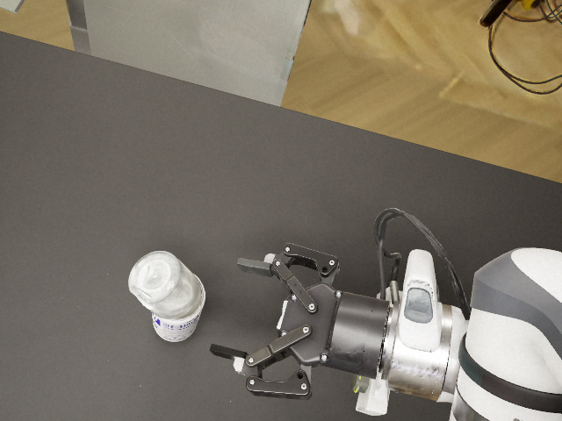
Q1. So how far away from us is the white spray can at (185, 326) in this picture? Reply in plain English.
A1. Looking through the camera, the white spray can at (185, 326) is about 60.8 centimetres away.

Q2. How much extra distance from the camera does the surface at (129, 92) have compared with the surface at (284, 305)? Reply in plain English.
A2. The front-to-back separation from the surface at (284, 305) back to the surface at (129, 92) is 32.3 centimetres.

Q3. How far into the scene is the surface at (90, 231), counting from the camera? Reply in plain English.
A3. From the lens, the surface at (90, 231) is about 75.0 centimetres away.

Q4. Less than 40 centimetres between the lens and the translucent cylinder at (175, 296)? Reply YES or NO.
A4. NO.

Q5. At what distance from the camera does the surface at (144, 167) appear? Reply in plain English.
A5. The z-distance from the camera to the surface at (144, 167) is 80.1 centimetres.

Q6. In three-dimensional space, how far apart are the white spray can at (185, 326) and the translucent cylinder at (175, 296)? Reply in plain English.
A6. The estimated distance from the translucent cylinder at (175, 296) to the white spray can at (185, 326) is 8.9 centimetres.

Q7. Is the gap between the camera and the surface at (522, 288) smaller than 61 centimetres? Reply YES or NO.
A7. YES.

